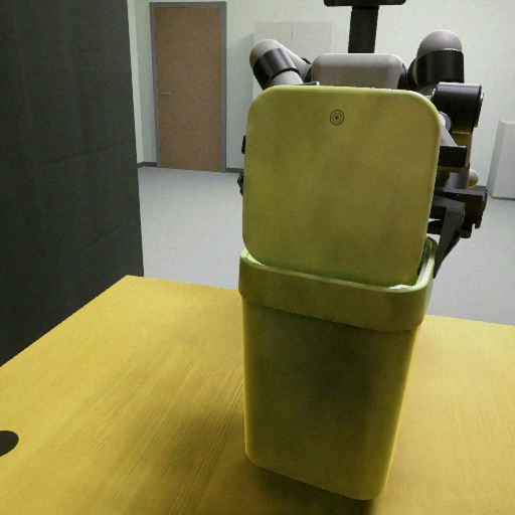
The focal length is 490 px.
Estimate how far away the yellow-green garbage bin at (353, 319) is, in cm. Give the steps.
True size: about 20.7 cm
Edge pixels: (238, 287), (430, 296)
Size in pixels = sqrt((430 - 238)^2 + (296 - 287)^2) = 192 px
Depth = focal length * true size / size in pixels = 490 * 20.7 / 192 = 52.8 cm
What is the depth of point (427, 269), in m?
0.542
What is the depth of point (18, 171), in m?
1.568
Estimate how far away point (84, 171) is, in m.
1.966
